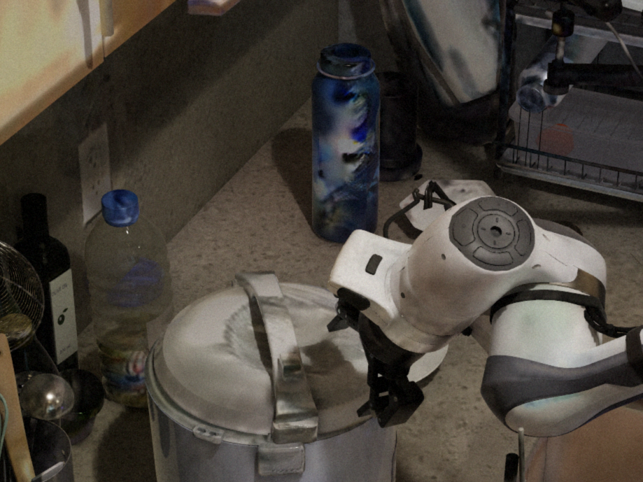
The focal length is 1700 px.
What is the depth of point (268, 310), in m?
1.792
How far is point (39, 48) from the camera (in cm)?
147.2
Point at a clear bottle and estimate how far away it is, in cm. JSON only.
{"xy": [135, 312], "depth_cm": 201.0}
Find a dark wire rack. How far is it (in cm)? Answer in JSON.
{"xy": [530, 14], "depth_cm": 236.1}
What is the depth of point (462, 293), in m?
1.430
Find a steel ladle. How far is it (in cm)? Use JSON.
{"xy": [53, 401], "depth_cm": 177.5}
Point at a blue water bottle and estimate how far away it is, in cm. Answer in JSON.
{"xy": [357, 154], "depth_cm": 231.7}
